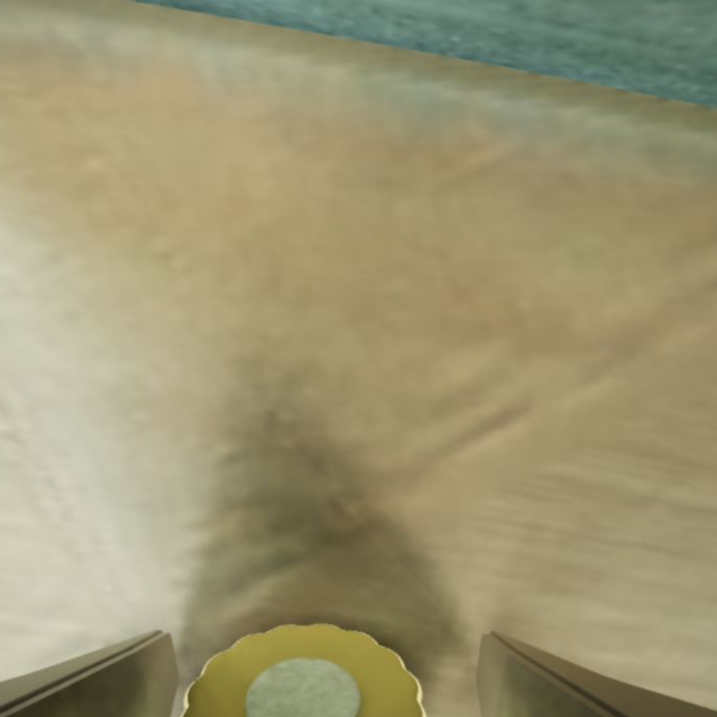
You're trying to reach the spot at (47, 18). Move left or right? Should be left.
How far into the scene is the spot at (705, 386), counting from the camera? Approximately 12.4 cm.
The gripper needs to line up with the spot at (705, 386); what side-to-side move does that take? Roughly 6.4 cm right for the spot at (705, 386).
